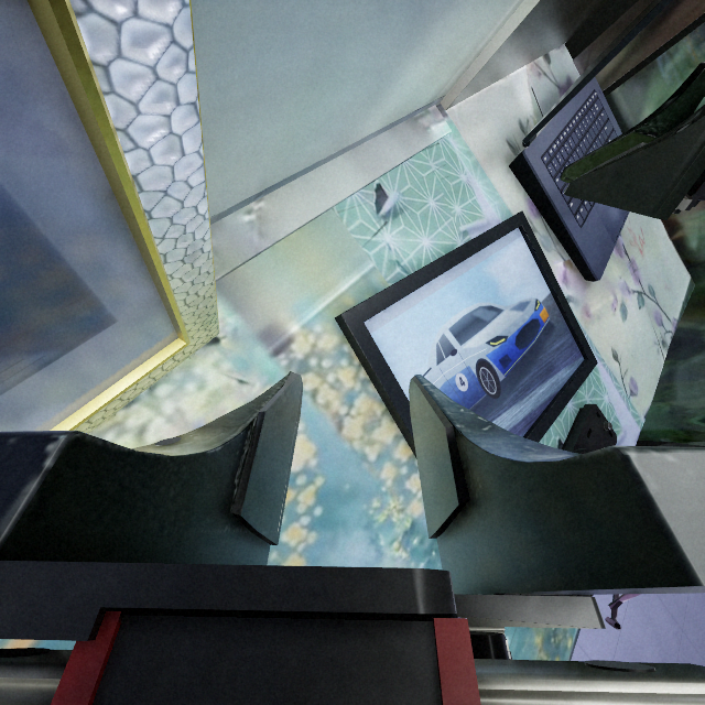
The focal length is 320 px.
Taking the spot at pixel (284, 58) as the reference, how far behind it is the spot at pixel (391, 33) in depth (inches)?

1.7 in

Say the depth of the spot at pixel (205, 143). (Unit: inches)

6.4 in

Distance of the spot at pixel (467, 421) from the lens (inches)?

3.5 in

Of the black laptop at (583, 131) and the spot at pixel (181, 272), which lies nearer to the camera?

The spot at pixel (181, 272)

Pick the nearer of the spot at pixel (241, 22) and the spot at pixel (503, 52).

The spot at pixel (241, 22)

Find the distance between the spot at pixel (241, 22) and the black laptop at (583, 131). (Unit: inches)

24.5 in

